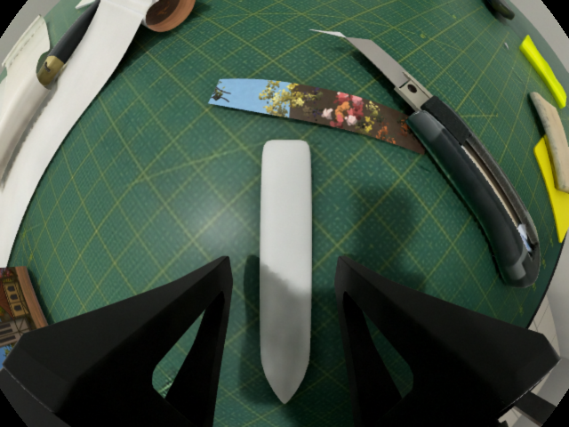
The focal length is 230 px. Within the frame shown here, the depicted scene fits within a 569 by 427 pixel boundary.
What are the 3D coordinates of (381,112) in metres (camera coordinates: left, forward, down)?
(-0.054, 0.112, -0.056)

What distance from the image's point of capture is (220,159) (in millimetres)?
113

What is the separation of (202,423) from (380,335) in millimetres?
95

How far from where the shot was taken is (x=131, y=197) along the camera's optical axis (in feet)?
0.37

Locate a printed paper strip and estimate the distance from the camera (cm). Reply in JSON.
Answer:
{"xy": [355, 118], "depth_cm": 11.1}

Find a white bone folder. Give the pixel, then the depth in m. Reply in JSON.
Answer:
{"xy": [289, 165], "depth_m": 0.106}

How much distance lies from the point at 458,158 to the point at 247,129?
0.11 m

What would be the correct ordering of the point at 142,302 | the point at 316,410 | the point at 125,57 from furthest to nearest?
1. the point at 125,57
2. the point at 316,410
3. the point at 142,302

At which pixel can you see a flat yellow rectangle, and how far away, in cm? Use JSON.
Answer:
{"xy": [539, 157], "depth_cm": 10.8}

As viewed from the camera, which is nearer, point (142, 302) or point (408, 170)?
point (142, 302)

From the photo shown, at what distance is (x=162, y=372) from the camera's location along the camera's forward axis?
102 millimetres

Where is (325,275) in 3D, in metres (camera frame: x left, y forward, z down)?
(-0.020, 0.107, 0.030)

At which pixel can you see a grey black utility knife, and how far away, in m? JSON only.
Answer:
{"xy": [510, 254], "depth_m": 0.088}

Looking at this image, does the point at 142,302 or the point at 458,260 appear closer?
the point at 142,302

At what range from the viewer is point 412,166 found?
11.2 centimetres

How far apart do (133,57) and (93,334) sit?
0.19 m

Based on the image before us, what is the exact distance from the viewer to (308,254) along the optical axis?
103 millimetres

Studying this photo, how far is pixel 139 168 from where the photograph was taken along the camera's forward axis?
11.3 centimetres

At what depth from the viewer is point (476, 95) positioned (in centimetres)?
11.7

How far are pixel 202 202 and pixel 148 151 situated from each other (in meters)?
0.05

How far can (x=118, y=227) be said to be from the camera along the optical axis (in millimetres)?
110
